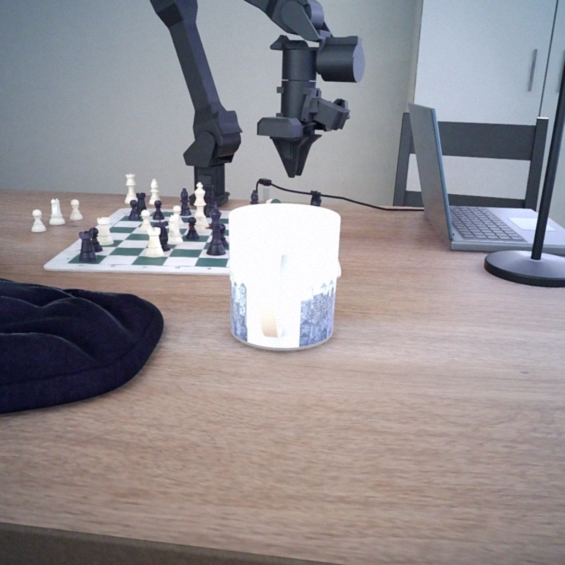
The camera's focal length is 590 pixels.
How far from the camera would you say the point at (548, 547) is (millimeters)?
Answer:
298
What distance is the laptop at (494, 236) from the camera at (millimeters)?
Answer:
842
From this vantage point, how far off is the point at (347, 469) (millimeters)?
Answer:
354
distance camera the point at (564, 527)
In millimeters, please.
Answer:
312
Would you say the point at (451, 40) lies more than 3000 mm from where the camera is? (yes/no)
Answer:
No.
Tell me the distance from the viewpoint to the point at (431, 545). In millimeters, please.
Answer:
297
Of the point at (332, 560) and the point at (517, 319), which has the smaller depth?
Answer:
point at (332, 560)
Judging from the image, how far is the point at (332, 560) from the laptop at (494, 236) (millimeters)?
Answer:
652
